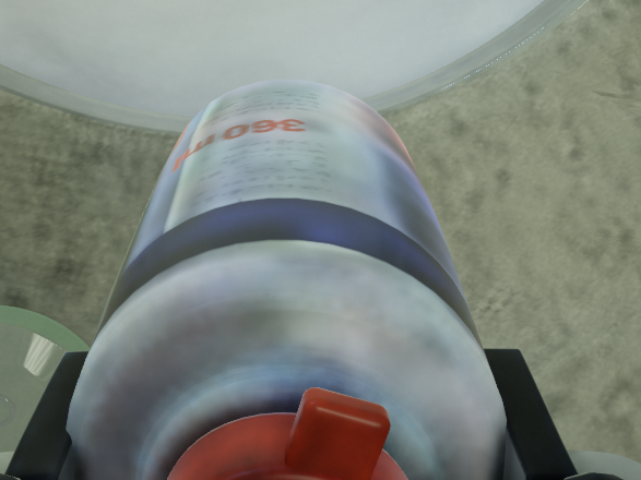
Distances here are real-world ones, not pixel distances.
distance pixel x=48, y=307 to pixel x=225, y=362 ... 20.3 centimetres
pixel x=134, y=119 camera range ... 29.4 centimetres
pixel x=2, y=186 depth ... 29.1 centimetres
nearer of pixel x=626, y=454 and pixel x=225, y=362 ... Pixel x=225, y=362
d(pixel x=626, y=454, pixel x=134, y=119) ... 20.7 centimetres
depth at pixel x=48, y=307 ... 30.8 centimetres
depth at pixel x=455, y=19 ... 32.5 centimetres
